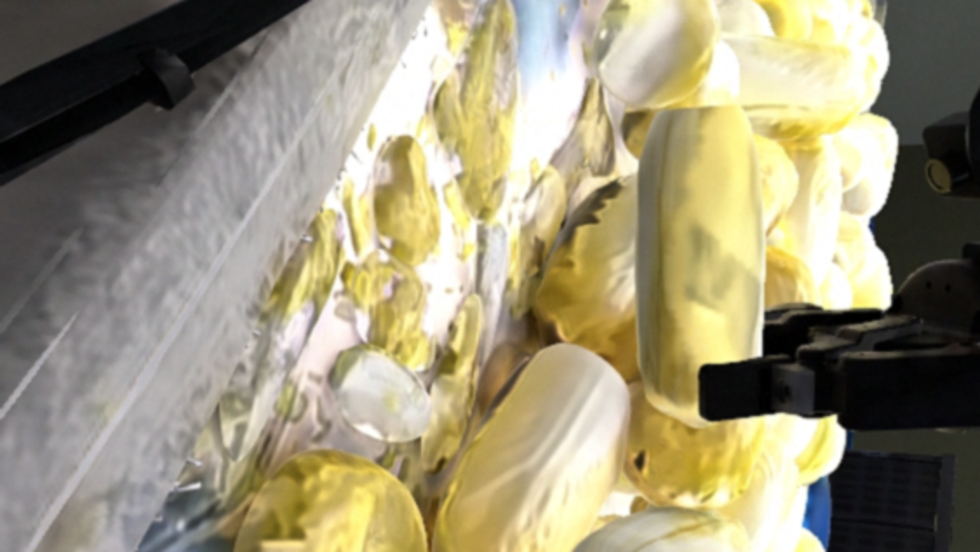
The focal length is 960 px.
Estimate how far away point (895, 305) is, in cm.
44.1
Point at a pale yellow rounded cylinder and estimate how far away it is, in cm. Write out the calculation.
Location: (702, 181)
Opposite edges: (699, 106), (699, 428)
Apparent size = 428 - 106 = 322 px
Real size ~ 12.0 cm
Distance from the camera = focal length * real size / apparent size = 960 * 12.0 / 322 = 35.8 cm
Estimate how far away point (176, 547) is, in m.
0.290
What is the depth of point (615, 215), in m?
0.522
